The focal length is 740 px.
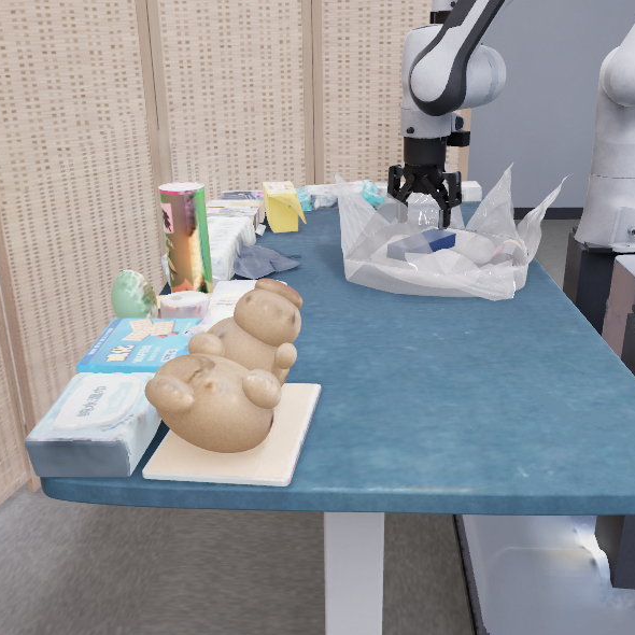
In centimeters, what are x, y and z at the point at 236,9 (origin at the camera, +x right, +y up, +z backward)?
(-22.9, 87.0, -209.8)

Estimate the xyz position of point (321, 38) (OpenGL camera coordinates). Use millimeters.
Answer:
(11, 835, -2222)

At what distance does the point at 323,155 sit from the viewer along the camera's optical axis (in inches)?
92.46

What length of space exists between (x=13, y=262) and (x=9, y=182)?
20.6 centimetres

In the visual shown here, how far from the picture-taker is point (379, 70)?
87.99 inches

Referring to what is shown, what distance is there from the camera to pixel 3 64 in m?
1.786

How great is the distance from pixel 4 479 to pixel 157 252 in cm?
76.3

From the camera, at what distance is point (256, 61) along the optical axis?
217.3 centimetres

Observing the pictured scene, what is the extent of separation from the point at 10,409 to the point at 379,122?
1363 mm

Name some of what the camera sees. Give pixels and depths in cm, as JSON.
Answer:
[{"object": "grey-blue cloth", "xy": [253, 255], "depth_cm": 145.4}, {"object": "translucent plastic bag", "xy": [375, 242], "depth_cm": 125.8}, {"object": "brown capybara plush", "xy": [240, 410], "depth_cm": 73.3}, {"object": "yellow snack bag", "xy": [284, 216], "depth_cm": 166.7}]

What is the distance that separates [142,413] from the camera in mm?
805

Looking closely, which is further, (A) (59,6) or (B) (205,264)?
(A) (59,6)

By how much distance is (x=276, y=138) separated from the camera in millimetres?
2277

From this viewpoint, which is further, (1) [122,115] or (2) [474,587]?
(1) [122,115]

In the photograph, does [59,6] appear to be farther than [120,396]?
Yes

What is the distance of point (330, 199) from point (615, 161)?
69.1 centimetres

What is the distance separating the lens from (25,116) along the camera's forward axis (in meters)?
1.852

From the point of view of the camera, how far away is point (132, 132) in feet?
6.741
